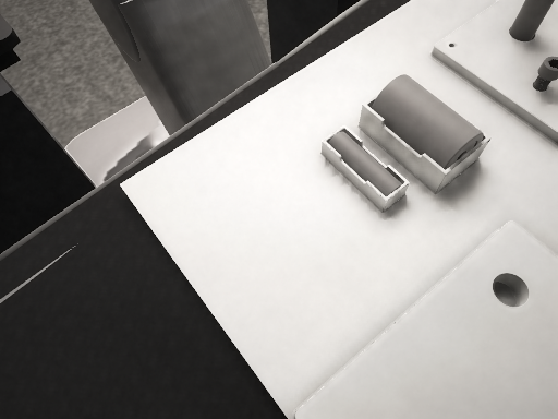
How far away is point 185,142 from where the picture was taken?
287 millimetres

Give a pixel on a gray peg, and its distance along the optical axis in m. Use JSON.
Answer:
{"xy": [534, 8], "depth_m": 0.270}

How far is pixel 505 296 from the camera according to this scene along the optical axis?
0.718 ft

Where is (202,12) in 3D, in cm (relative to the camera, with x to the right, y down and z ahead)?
(-7.4, -18.8, 40.4)

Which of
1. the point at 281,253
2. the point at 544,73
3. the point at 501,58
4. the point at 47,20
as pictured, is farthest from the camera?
the point at 47,20

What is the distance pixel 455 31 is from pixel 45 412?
1.123ft

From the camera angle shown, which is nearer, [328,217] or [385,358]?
[385,358]

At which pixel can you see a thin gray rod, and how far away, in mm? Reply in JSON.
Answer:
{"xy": [349, 150], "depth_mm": 249}

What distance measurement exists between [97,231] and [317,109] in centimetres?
16.1

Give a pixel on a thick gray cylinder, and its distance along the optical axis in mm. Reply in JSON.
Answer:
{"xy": [445, 129], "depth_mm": 230}

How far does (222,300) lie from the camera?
0.225m

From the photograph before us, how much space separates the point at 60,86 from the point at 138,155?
0.650 m

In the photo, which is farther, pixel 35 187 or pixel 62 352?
pixel 35 187

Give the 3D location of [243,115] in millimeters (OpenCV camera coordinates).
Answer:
(-24, -63, 283)

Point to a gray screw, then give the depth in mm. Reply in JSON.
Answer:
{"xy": [552, 72], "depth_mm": 254}

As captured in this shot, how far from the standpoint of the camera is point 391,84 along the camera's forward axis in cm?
24.7

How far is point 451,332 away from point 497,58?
193 millimetres

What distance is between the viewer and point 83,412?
208mm

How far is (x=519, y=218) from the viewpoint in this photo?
23.8 cm

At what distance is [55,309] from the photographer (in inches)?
9.18

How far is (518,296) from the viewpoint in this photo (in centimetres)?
21.6
